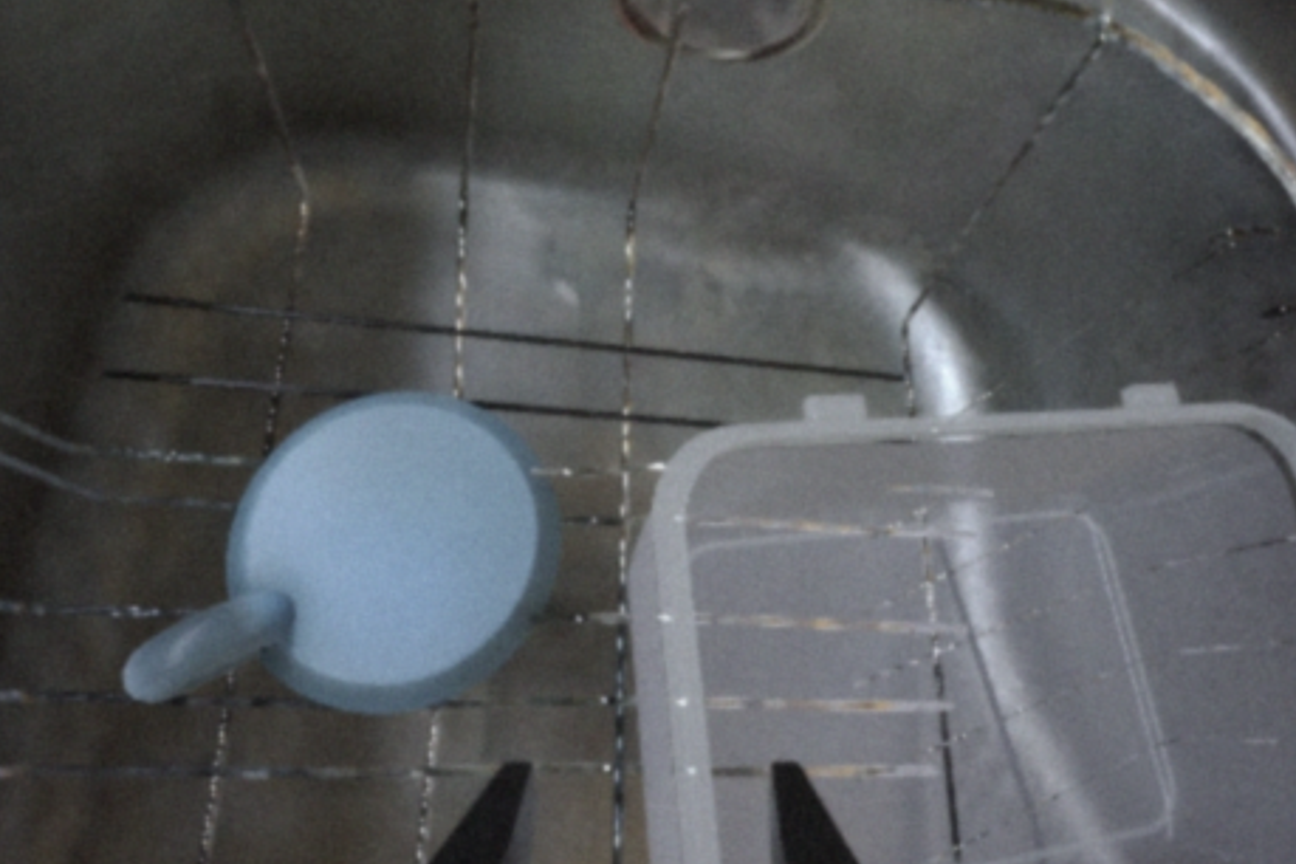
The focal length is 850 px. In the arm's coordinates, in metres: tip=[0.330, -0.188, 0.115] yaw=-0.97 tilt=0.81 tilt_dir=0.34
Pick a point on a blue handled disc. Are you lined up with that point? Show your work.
Blue handled disc: pixel (371, 560)
Where the gripper would land if lowered straight down: (529, 724)
Offset right in the picture ~ -0.052 m
Offset up in the picture ~ 0.043 m
Picture right, in the arm's axes = (cos(yaw), sin(yaw)) = (cos(-0.97), sin(-0.97)) = (0.565, -0.825)
Picture up, in the arm's axes = (-sin(yaw), cos(yaw)) = (0.825, 0.565)
Move = offset right * picture right + offset up * picture up = -0.052 * (0.565, -0.825) + 0.043 * (0.825, 0.565) = (0.006, 0.067) m
Target = tip + move = (0.330, -0.188) + (0.006, 0.067) = (0.336, -0.121) m
Length of the move = sqrt(0.006**2 + 0.067**2) = 0.067 m
Lined up (within 0.02 m)? 0.067 >= 0.02, so no
